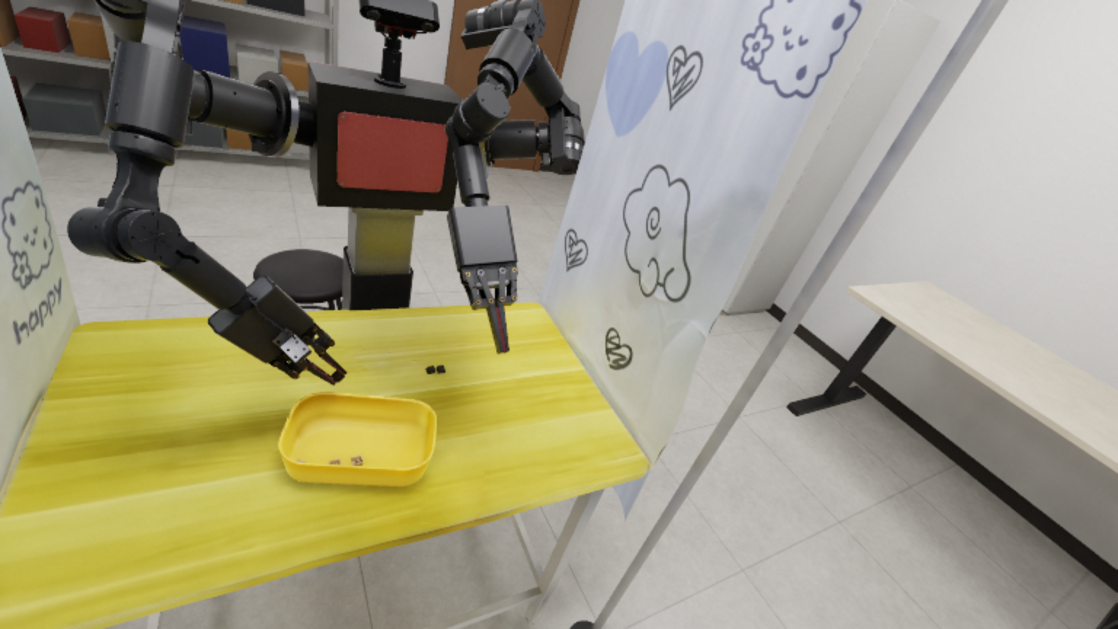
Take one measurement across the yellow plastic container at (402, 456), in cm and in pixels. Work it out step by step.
True size: about 16.5 cm
Edges: (355, 484), (359, 394)
Size in pixels = sqrt((359 - 355)^2 + (484 - 394)^2) = 90 px
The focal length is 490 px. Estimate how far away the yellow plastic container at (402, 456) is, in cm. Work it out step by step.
Distance from the camera = focal length * true size / size in pixels = 490 * 16.5 / 90 = 89.8 cm
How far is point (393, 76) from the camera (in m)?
1.07
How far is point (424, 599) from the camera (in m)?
1.40
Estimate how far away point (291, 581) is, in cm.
134.9
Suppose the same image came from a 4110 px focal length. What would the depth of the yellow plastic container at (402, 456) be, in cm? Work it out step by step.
Distance from the camera = focal length * true size / size in pixels = 4110 * 16.5 / 90 = 753.5 cm
